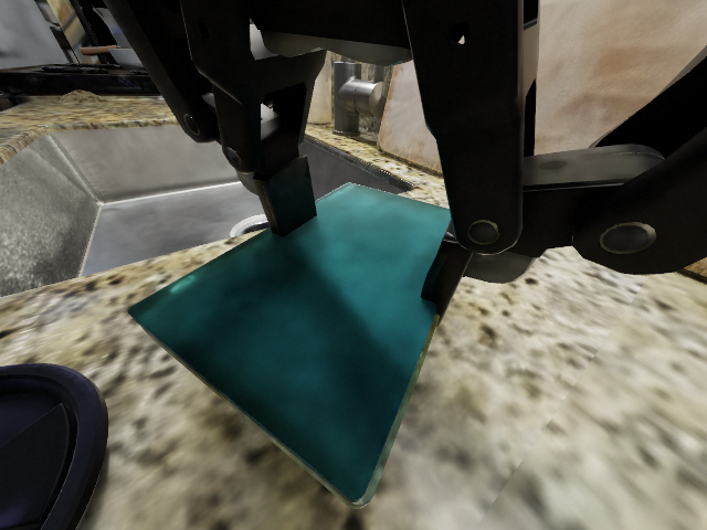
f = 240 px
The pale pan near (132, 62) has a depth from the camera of 73.2 centimeters.
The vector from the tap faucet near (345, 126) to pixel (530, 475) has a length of 48.1 centimeters.
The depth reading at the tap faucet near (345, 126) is 42.8 centimeters.
